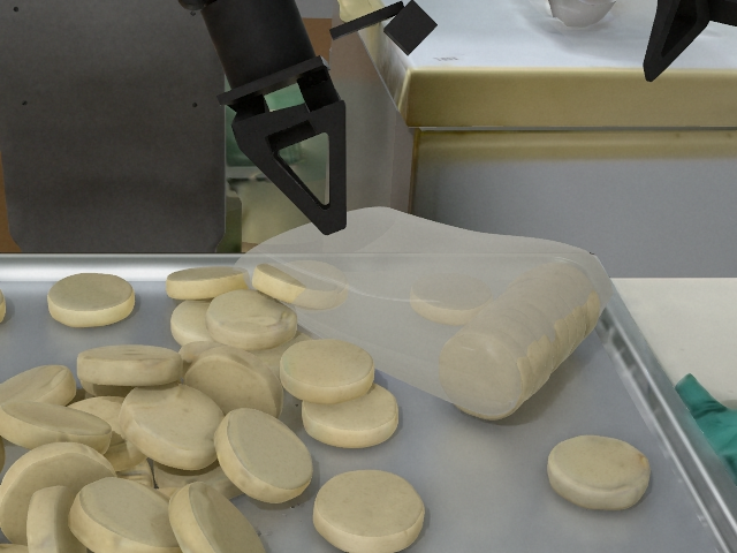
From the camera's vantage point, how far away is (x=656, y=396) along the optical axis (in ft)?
2.192

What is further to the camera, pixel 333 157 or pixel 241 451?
pixel 333 157

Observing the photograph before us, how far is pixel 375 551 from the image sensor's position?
54.4cm

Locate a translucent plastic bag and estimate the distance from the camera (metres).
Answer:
(470, 338), 0.626 metres

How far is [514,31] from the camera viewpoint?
127.7cm

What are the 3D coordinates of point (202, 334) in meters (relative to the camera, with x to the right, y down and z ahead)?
(-0.099, 0.034, 0.694)

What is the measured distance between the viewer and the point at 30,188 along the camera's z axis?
0.980 meters

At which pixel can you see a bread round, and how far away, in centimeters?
(268, 280), 70.3 centimeters

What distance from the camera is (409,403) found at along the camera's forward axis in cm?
66.3

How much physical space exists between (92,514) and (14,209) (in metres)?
0.552

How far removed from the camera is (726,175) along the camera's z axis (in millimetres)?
1236

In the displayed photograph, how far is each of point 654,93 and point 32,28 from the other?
0.606 m

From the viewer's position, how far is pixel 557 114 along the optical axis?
1.168 m

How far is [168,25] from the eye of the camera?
36.57 inches

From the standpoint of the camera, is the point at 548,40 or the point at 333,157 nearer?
the point at 333,157

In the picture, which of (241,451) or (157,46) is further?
(157,46)

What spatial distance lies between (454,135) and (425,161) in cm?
3.9

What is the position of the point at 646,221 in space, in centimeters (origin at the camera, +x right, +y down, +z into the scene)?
(29.7, -5.8, 124.9)

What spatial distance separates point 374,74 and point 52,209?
486 mm
